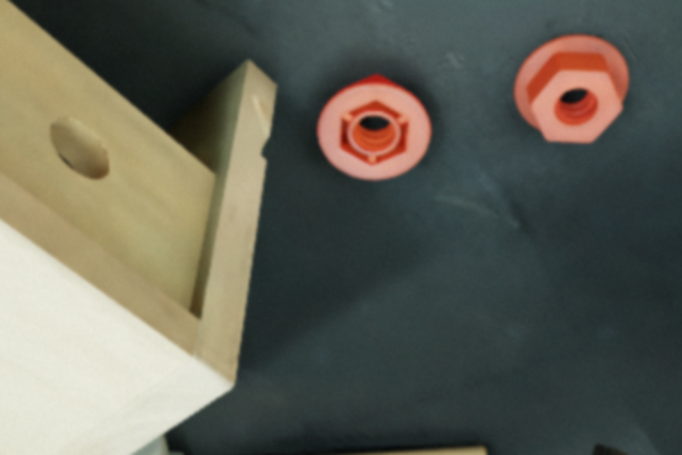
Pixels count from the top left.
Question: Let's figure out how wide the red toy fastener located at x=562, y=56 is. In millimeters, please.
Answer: I'd put it at 31 mm.

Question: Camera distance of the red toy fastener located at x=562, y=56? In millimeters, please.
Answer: It's about 302 mm away.

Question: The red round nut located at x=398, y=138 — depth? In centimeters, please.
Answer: Approximately 31.5 cm.

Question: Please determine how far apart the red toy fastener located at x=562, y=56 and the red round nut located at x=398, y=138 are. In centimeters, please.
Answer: Somewhere around 5.4 cm.

